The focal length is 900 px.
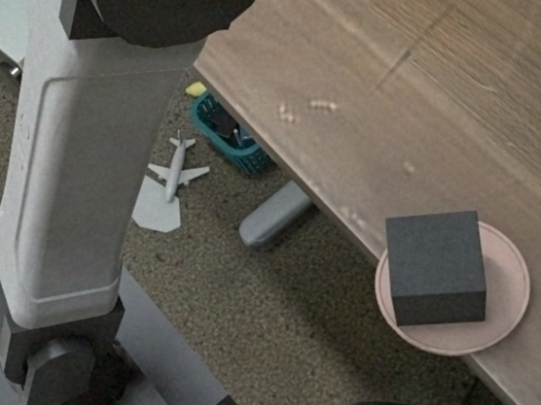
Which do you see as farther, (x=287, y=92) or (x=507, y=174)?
(x=287, y=92)

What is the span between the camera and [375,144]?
64.8cm

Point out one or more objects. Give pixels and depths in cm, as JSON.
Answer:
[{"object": "white toy airplane", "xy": [170, 175], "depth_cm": 166.6}, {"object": "dark block", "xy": [446, 271], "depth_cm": 53.2}]

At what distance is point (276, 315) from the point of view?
1.52 meters

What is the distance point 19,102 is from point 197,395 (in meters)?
0.27

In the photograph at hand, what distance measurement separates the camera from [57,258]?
0.42 meters

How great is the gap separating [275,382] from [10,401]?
2.938 feet

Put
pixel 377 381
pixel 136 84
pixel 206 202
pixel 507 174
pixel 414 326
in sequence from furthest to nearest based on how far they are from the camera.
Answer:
pixel 206 202 > pixel 377 381 > pixel 507 174 > pixel 414 326 > pixel 136 84

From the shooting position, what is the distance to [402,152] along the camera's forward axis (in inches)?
25.22

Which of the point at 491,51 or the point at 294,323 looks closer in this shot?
the point at 491,51

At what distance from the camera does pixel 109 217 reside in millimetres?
412

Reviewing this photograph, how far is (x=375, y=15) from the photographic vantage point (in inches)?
27.61

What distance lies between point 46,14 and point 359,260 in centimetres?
124.9

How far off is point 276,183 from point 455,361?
449 millimetres

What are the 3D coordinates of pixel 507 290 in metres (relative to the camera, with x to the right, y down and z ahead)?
(0.147, 0.055, 0.576)

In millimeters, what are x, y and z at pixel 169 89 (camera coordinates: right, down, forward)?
(-40, -45, 355)

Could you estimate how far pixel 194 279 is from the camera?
158.3 centimetres

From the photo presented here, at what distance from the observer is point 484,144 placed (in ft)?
2.07
